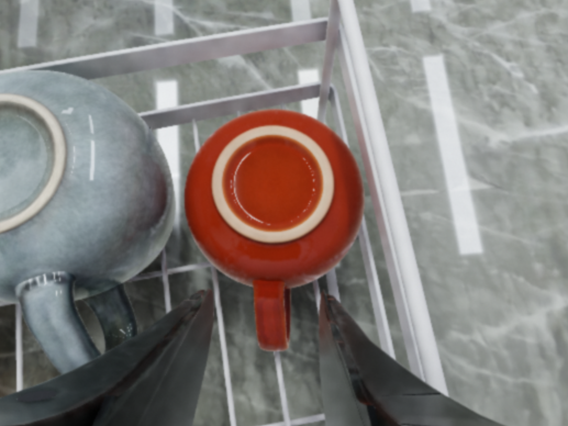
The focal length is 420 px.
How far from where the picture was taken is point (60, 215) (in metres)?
0.144

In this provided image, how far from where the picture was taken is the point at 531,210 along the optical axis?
0.889ft

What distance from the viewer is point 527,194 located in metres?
0.273

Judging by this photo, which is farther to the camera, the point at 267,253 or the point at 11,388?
the point at 11,388

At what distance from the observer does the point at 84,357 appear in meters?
0.155

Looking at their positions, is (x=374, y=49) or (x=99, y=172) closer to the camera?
(x=99, y=172)

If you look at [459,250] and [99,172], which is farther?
[459,250]

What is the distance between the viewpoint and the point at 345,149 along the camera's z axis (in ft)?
0.593

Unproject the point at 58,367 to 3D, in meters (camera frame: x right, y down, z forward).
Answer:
(-0.083, 0.057, 0.155)

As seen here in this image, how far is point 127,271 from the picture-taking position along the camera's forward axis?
180 millimetres

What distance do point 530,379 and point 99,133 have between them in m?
0.268

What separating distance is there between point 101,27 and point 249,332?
0.249 metres

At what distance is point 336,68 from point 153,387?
26.1 cm

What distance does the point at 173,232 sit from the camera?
0.901ft

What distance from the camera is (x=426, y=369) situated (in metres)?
0.117

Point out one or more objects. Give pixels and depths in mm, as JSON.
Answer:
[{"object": "red-orange cup", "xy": [262, 222], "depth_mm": 169}, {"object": "grey blue cup", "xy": [9, 146], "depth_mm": 150}, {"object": "white wire dish rack", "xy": [410, 293], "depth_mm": 121}]

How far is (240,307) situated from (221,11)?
0.718 ft

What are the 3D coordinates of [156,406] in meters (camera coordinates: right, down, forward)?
(-0.028, 0.042, 0.091)
